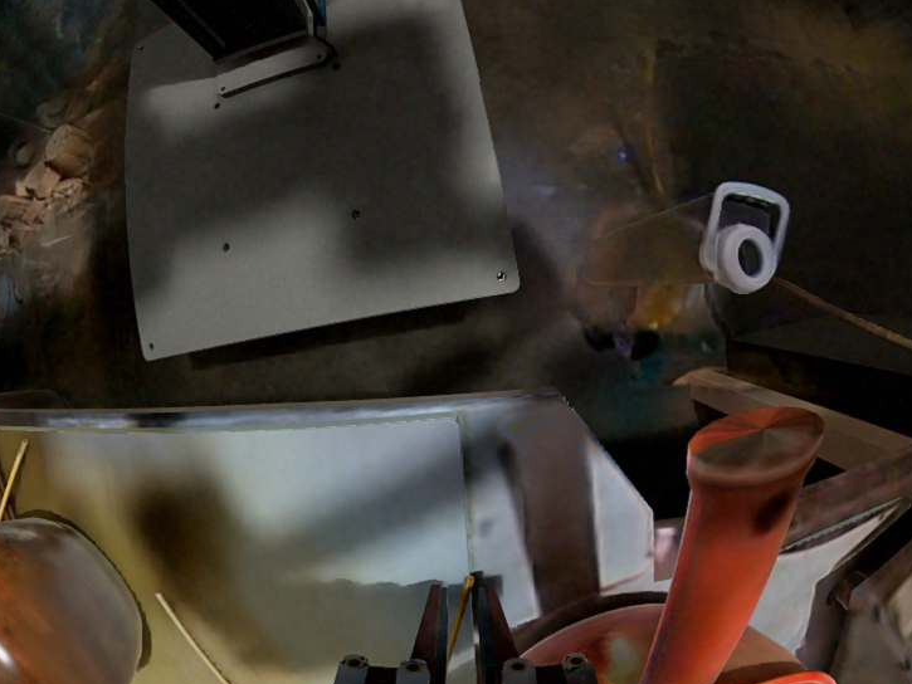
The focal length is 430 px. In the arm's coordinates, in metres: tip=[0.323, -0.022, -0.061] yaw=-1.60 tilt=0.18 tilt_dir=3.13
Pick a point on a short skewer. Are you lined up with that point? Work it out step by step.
Short skewer: pixel (466, 589)
Where the gripper would land: (462, 596)
Offset right in the image ≈ 0.001 m
Offset up in the image ≈ 0.005 m
Image right, in the arm's axes = (cos(yaw), sin(yaw)) = (cos(-1.60), sin(-1.60)) = (-0.029, -1.000)
Image up, in the arm's axes = (-sin(yaw), cos(yaw)) = (1.000, -0.029)
Move = offset right * image right + offset up * image up = 0.001 * (-0.029, -1.000) + 0.005 * (1.000, -0.029) = (0.005, -0.001) m
Target = tip + move = (0.323, -0.022) + (0.005, -0.001) = (0.328, -0.023) m
Length of the move = sqrt(0.005^2 + (-0.001)^2) = 0.005 m
Lined up (within 0.02 m)? 0.005 < 0.02, so yes
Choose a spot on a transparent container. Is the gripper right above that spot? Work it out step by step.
Transparent container: pixel (723, 242)
Where the gripper would land: (462, 596)
Offset right in the image ≈ 0.299 m
Offset up in the image ≈ 0.205 m
Image right, in the arm's axes = (cos(yaw), sin(yaw)) = (cos(-1.60), sin(-1.60)) = (-0.029, -1.000)
Image up, in the arm's axes = (-sin(yaw), cos(yaw)) = (1.000, -0.029)
Move = offset right * image right + offset up * image up = 0.299 * (-0.029, -1.000) + 0.205 * (1.000, -0.029) = (0.196, -0.305) m
Target = tip + move = (0.323, -0.022) + (0.196, -0.305) = (0.519, -0.327) m
Length of the move = sqrt(0.196^2 + (-0.305)^2) = 0.363 m
Lined up (within 0.02 m)? 0.363 >= 0.02, so no
